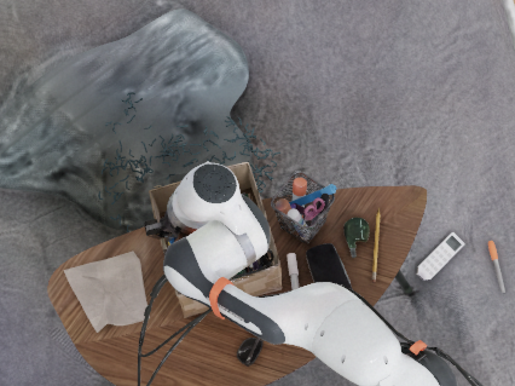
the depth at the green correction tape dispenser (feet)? 7.1
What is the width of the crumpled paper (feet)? 0.4
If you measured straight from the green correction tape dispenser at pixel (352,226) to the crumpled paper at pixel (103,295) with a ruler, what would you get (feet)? 1.6
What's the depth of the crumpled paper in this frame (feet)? 6.9
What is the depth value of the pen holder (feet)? 6.9
